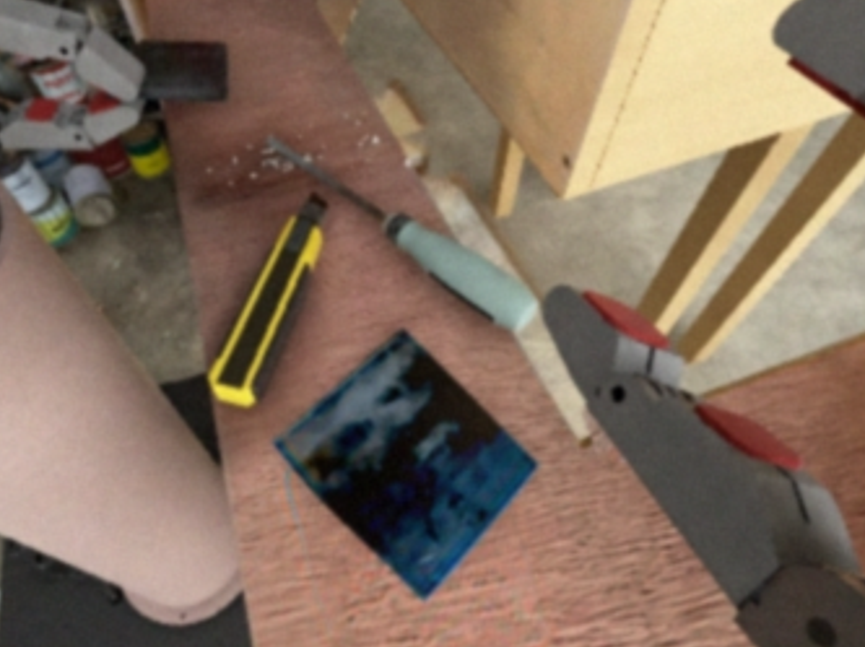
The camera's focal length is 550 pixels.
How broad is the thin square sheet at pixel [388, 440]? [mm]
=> ~99 millimetres
